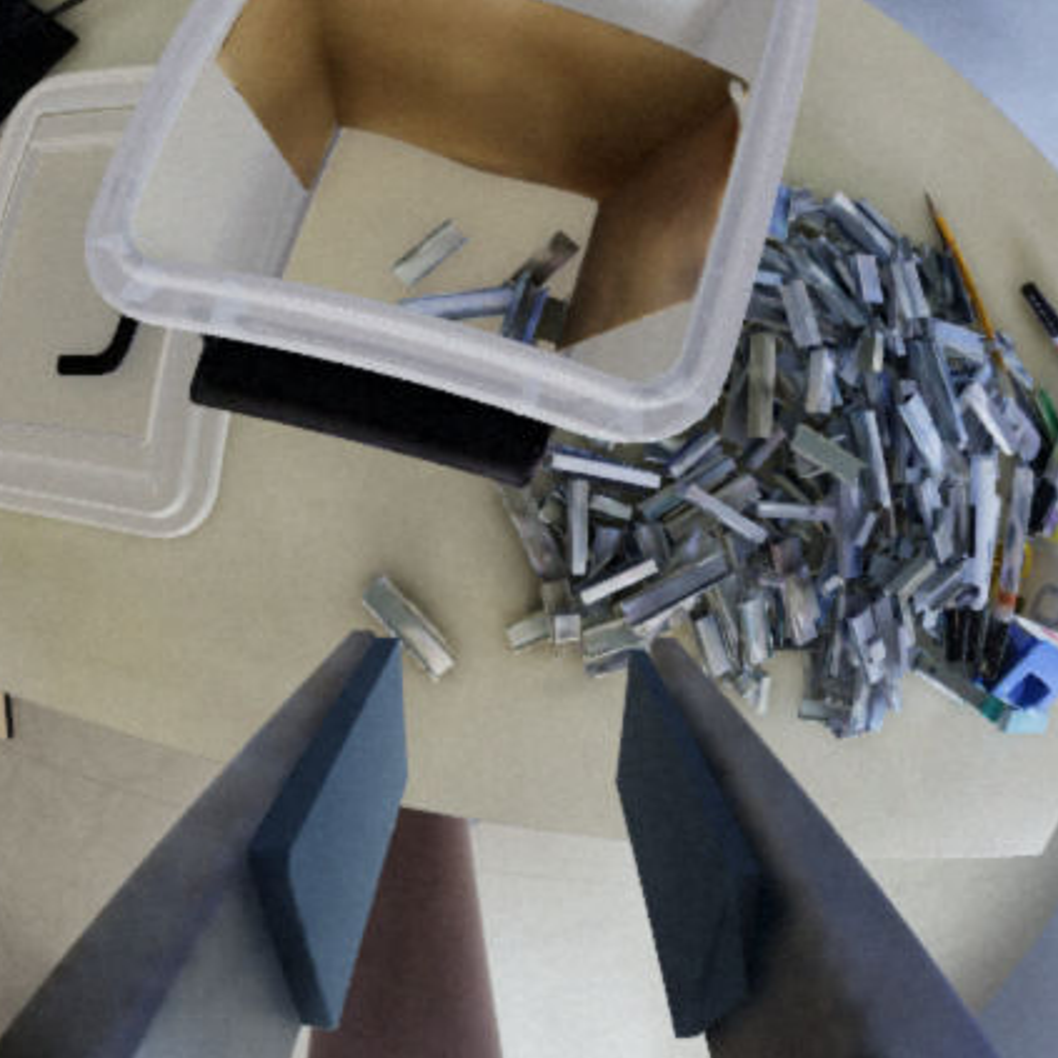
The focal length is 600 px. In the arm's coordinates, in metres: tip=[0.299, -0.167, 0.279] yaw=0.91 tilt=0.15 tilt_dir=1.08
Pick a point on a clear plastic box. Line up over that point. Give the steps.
Clear plastic box: pixel (323, 331)
Where the gripper would land: (449, 520)
Gap right in the image: about -0.035 m
Gap up in the image: about 0.063 m
Image right, in the arm's axes = (cos(yaw), sin(yaw)) = (cos(0.91), sin(0.91)) = (0.614, 0.790)
Image up, in the arm's axes = (-sin(yaw), cos(yaw)) = (-0.790, 0.614)
Move = gap right * image right + gap up * image up = -0.035 * (0.614, 0.790) + 0.063 * (-0.790, 0.614) = (-0.071, 0.011) m
Target = tip + move = (0.299, -0.167) + (-0.071, 0.011) = (0.228, -0.156) m
Length of the move = sqrt((-0.071)^2 + 0.011^2) = 0.072 m
Lined up before the move (within 0.02 m)? 0.072 >= 0.02, so no
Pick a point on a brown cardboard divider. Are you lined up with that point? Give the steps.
Brown cardboard divider: pixel (626, 126)
Where the gripper would land: (449, 520)
Gap right in the image: about 0.058 m
Gap up in the image: about 0.159 m
Image right, in the arm's axes = (cos(yaw), sin(yaw)) = (cos(0.91), sin(0.91)) = (0.614, 0.790)
Image up, in the arm's axes = (-sin(yaw), cos(yaw)) = (-0.790, 0.614)
Move = gap right * image right + gap up * image up = 0.058 * (0.614, 0.790) + 0.159 * (-0.790, 0.614) = (-0.090, 0.143) m
Target = tip + move = (0.299, -0.167) + (-0.090, 0.143) = (0.209, -0.024) m
Length of the move = sqrt((-0.090)^2 + 0.143^2) = 0.169 m
Lined up (within 0.02 m)? 0.169 >= 0.02, so no
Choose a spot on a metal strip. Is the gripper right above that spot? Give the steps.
Metal strip: pixel (646, 609)
Where the gripper would land: (449, 520)
Gap right in the image: about 0.085 m
Gap up in the image: about -0.034 m
Image right, in the arm's axes = (cos(yaw), sin(yaw)) = (cos(0.91), sin(0.91)) = (0.614, 0.790)
Image up, in the arm's axes = (-sin(yaw), cos(yaw)) = (-0.790, 0.614)
Move = gap right * image right + gap up * image up = 0.085 * (0.614, 0.790) + (-0.034) * (-0.790, 0.614) = (0.079, 0.046) m
Target = tip + move = (0.299, -0.167) + (0.079, 0.046) = (0.378, -0.121) m
Length of the move = sqrt(0.079^2 + 0.046^2) = 0.091 m
Lined up (within 0.02 m)? 0.091 >= 0.02, so no
